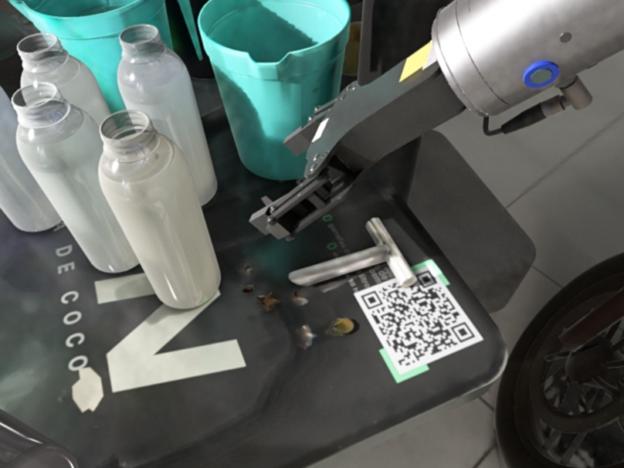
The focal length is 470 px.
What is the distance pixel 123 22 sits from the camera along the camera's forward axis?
19.82 inches

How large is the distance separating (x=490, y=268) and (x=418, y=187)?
0.261 metres

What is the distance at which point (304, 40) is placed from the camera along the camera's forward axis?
0.567 m

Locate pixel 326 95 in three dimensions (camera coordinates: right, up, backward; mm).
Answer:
(15, 147, -499)

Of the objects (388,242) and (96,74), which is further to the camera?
(96,74)

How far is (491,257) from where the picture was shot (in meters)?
0.991

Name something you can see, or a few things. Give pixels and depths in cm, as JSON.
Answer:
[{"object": "filled clear bottle", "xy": [143, 200], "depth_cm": 34.3}]

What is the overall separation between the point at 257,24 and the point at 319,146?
0.346m

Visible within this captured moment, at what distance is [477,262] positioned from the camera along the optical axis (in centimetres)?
98.4

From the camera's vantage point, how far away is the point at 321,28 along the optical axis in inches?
21.39

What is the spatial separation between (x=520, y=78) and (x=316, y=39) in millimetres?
399

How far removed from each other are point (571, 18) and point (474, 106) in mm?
50

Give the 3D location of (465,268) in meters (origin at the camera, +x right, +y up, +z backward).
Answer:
(0.317, -0.070, -0.975)

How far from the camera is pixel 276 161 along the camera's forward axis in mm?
549

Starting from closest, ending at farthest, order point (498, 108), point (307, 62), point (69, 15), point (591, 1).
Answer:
point (591, 1) → point (498, 108) → point (307, 62) → point (69, 15)

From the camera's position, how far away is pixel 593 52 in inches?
7.49

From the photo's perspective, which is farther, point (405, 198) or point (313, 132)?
point (405, 198)

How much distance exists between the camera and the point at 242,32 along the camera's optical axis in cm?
55.1
